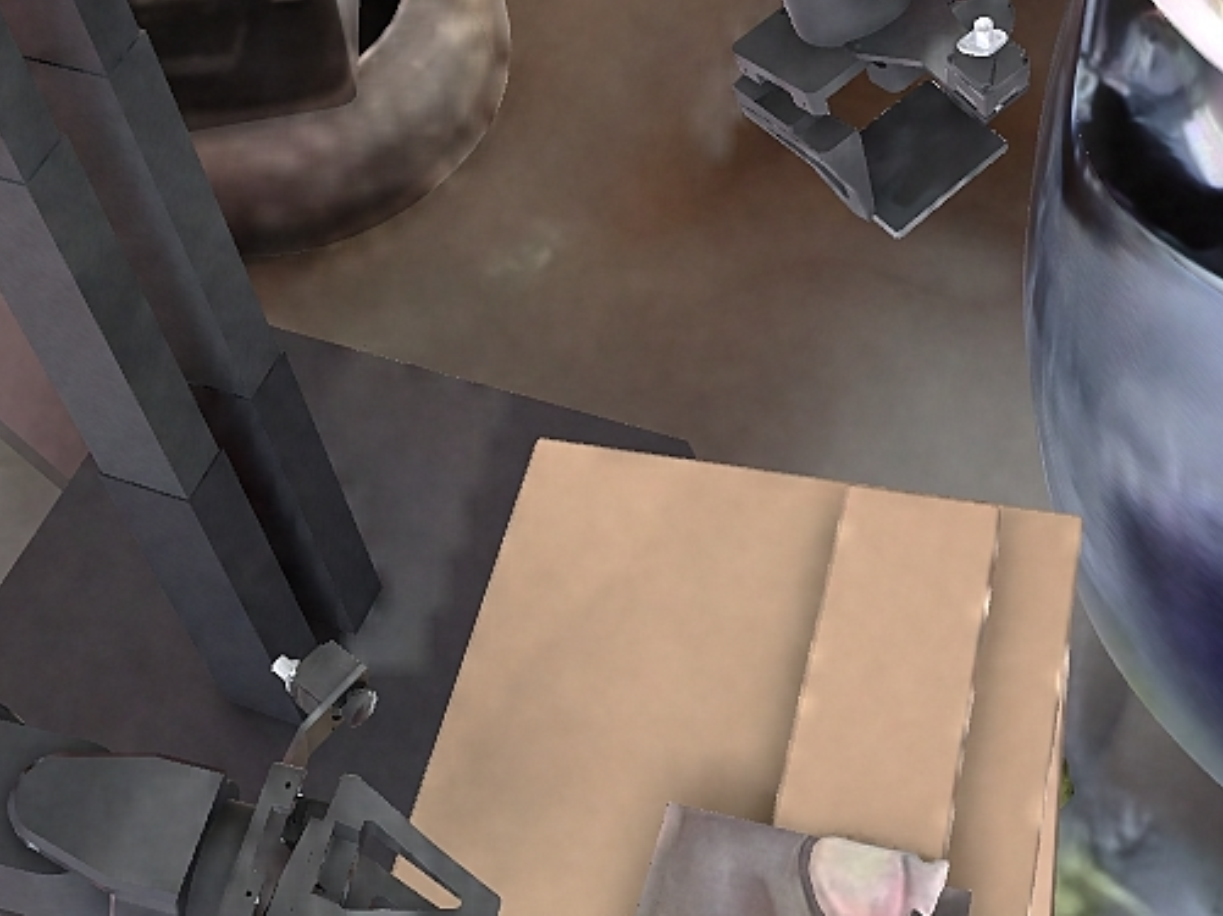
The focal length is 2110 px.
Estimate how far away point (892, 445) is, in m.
2.189
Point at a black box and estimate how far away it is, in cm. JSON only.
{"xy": [252, 23], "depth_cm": 222.2}
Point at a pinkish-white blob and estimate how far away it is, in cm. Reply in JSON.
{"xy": [899, 883], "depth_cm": 94.2}
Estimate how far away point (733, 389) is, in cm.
226.1
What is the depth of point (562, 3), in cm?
268.6
